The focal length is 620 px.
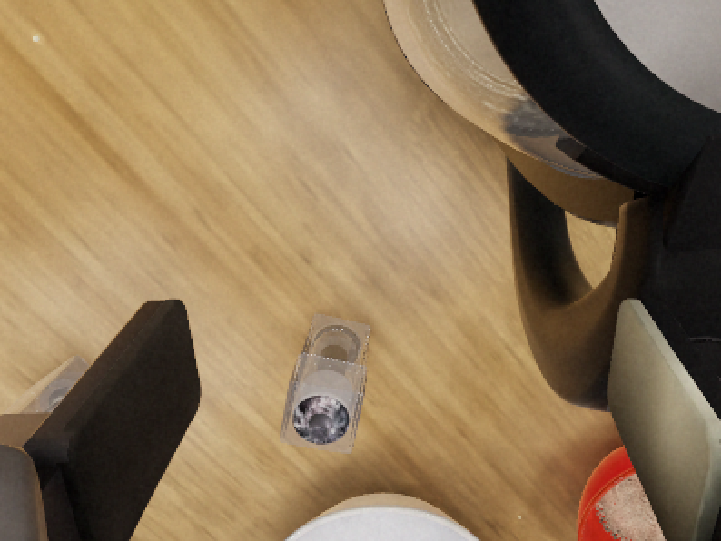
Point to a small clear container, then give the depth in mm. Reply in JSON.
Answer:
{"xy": [342, 363], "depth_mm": 328}

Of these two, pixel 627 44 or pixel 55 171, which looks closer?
pixel 627 44

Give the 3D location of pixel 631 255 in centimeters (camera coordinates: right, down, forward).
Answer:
(5.5, -0.3, 12.0)

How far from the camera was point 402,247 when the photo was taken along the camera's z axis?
1.180ft

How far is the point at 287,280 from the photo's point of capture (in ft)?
1.221

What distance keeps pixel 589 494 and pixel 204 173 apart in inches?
11.49

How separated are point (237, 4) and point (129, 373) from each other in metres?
0.277

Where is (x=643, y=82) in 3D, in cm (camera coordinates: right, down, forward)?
(4.6, -3.0, 9.5)

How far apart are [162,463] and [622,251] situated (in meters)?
0.095

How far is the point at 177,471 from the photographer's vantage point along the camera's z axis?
1.402 ft

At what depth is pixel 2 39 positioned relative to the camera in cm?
33.5

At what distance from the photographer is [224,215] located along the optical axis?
0.360m

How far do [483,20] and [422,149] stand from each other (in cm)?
23.8

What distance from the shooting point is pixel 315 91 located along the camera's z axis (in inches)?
13.08

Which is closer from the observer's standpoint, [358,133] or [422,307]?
[358,133]

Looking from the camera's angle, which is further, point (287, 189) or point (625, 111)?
point (287, 189)

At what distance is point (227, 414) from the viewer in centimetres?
40.9

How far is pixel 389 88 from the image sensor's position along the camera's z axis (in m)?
0.328
